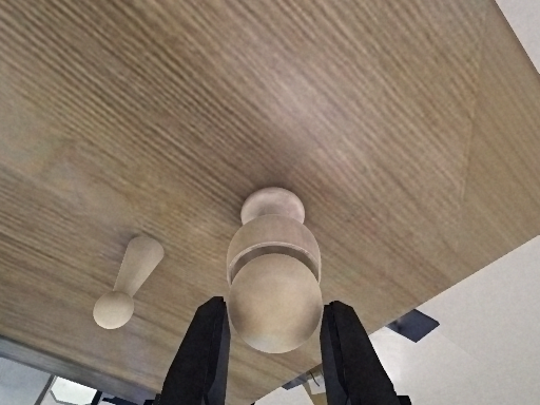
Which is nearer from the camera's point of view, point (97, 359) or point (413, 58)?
point (413, 58)

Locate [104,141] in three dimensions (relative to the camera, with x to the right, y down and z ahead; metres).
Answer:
(-0.093, -0.034, 0.162)

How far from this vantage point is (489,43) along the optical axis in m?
0.139

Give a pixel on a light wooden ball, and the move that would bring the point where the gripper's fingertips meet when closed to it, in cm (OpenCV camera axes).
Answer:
(285, 321), offset (0.3, -0.3, -1.5)

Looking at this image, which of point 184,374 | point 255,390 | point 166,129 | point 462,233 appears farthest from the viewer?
point 255,390

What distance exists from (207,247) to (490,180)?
0.189 m

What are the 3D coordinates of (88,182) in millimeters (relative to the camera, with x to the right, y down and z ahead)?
(-111, -12, 176)

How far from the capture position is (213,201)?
184 millimetres

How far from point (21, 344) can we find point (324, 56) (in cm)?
34.9

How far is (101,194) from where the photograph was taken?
180 millimetres

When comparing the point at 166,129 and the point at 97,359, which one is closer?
the point at 166,129

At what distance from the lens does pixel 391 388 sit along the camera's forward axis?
0.085 meters

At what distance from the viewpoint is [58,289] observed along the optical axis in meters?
0.223

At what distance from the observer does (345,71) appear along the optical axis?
14.4 centimetres

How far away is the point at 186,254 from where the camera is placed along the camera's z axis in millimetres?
206

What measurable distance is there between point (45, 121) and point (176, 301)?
0.152 meters

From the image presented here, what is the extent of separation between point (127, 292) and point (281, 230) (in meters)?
0.102

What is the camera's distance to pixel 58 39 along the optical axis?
0.136m
